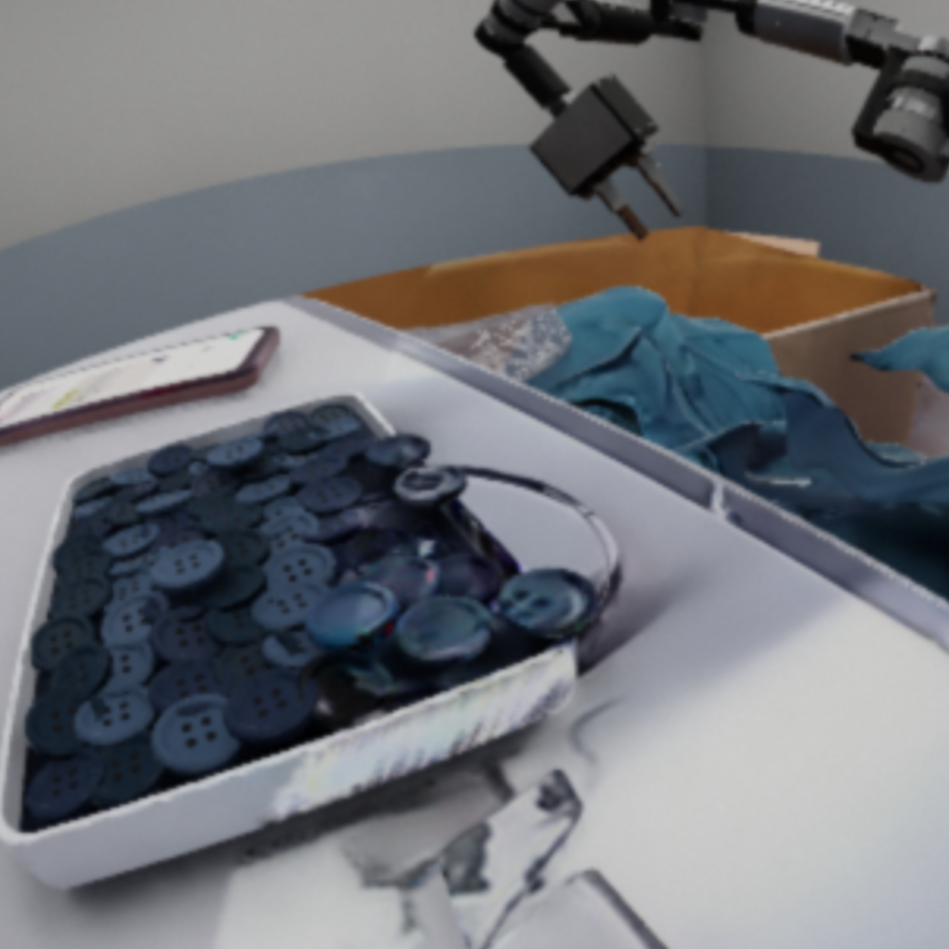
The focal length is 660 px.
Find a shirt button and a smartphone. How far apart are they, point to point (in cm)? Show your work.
Shirt button: pixel (334, 617), depth ≈ 9.4 cm
Smartphone: pixel (142, 388), depth ≈ 23.9 cm
Gap across the image ≈ 14.6 cm
Depth gap = 23.9 - 9.4 = 14.5 cm
Total distance = √(gap across the image² + depth gap²) = √(14.6² + 14.5²) = 20.6 cm
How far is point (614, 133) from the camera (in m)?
0.605
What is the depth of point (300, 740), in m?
0.084
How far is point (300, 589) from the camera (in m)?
0.110
